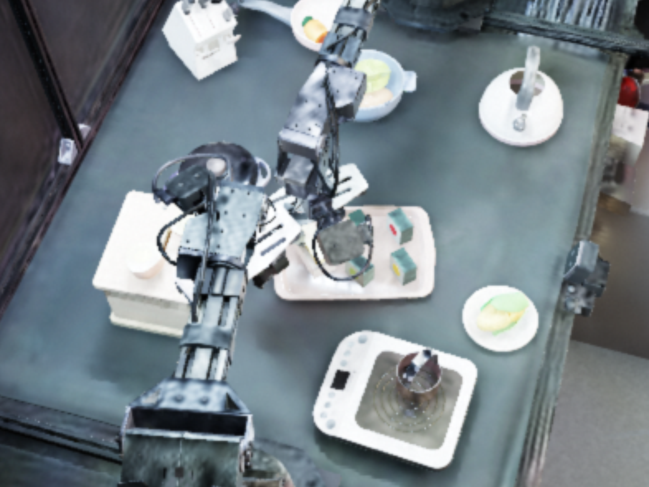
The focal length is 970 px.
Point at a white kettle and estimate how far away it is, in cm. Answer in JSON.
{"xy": [521, 103], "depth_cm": 137.7}
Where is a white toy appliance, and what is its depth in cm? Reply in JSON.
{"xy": [360, 390], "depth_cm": 122.3}
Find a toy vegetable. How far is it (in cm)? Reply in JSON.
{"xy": [492, 319], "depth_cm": 126.1}
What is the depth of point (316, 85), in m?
1.131
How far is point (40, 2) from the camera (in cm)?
127.0
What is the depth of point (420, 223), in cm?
136.7
